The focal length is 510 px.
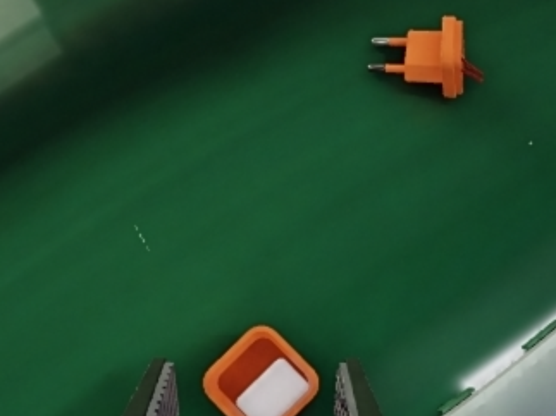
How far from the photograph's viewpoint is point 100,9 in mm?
264

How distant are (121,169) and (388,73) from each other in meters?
0.138

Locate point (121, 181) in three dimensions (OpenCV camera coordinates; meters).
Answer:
(-0.072, -0.014, 0.230)

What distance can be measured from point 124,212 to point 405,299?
0.131m

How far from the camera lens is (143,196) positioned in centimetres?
22.7

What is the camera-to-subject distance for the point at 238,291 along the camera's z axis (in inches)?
8.39

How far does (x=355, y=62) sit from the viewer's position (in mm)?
251

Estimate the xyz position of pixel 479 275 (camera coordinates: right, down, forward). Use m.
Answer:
(0.091, 0.028, 0.217)

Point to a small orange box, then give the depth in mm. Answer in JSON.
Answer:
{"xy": [262, 397], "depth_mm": 170}

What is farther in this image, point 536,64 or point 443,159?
point 536,64

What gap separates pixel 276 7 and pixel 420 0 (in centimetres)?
8.1

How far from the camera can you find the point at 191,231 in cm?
22.2

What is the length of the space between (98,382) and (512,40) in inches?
10.93

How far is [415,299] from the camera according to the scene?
8.38 inches

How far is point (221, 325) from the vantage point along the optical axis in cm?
20.8

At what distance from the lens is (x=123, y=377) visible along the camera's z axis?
20.1 cm

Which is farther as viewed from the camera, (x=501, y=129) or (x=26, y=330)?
(x=501, y=129)

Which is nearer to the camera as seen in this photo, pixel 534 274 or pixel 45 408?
pixel 45 408
